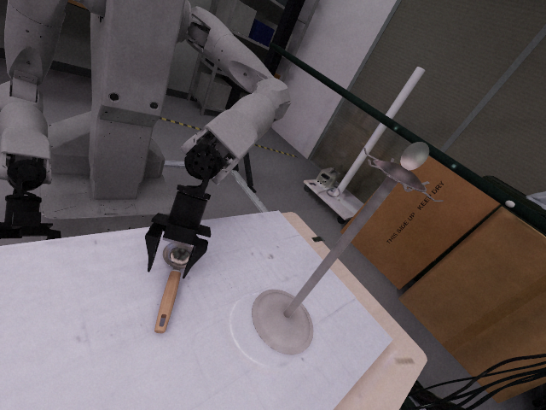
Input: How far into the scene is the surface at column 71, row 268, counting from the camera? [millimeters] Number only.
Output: 454
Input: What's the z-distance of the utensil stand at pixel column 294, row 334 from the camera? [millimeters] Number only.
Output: 525
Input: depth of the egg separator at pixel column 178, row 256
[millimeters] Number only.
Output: 569
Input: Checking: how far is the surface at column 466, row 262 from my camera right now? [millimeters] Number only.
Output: 1573
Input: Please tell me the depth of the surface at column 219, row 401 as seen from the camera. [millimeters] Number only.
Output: 395
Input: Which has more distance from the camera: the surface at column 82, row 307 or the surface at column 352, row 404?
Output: surface at column 352, row 404
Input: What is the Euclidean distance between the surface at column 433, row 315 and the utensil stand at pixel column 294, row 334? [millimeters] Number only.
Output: 1645
